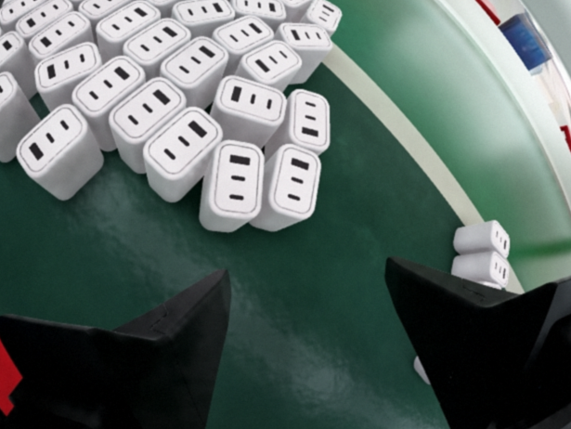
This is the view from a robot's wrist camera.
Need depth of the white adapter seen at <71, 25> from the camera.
131 millimetres
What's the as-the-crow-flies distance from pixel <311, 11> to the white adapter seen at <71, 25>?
189 millimetres
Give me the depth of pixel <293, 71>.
189 millimetres
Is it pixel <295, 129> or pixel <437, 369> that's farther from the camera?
pixel <295, 129>
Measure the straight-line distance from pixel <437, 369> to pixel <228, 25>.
223 millimetres
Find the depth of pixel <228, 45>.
172 millimetres
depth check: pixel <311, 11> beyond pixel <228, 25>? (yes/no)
yes
